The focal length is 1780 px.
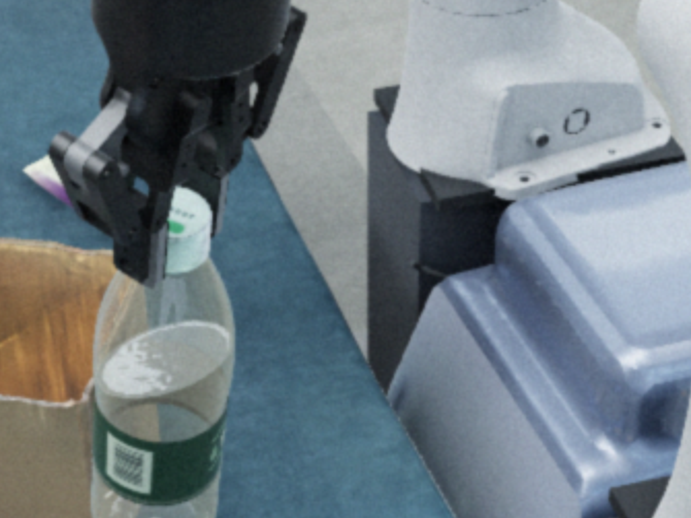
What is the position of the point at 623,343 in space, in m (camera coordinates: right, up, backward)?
(0.186, -0.057, -1.216)

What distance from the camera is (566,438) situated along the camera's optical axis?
49.17 inches

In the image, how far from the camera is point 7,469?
1.01m

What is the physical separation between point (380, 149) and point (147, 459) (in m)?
0.71

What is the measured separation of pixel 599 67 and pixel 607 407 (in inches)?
11.90

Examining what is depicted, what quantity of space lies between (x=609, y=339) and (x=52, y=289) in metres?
0.38

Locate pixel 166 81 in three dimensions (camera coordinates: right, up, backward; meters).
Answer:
(-0.067, 0.066, -0.663)

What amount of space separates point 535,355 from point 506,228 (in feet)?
0.33

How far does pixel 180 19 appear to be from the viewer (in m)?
0.63

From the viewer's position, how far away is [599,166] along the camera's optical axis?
4.648ft

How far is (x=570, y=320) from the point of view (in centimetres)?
125.9

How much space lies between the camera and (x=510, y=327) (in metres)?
1.34

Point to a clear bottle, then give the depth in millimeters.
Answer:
(149, 430), 803 millimeters

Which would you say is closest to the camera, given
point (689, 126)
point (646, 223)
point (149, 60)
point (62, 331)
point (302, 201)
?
point (149, 60)

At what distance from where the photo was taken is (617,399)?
1217 mm

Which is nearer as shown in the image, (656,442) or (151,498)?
(151,498)

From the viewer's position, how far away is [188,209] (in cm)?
75.1

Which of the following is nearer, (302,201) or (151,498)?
(151,498)
